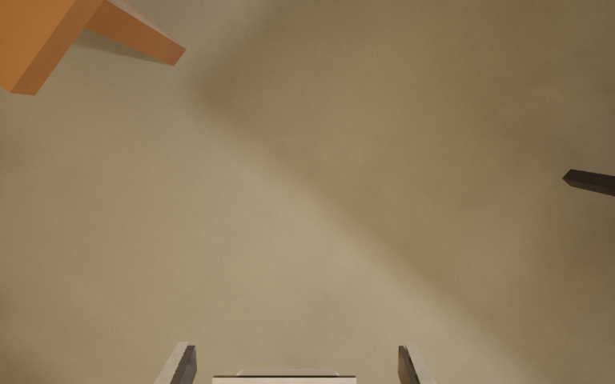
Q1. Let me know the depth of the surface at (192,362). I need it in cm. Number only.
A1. 18.1

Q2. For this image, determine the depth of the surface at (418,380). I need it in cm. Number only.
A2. 16.4

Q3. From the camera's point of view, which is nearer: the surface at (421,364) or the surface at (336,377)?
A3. surface at (336,377)

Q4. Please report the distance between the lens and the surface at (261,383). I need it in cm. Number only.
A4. 8.6

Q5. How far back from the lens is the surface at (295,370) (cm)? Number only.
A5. 10.1

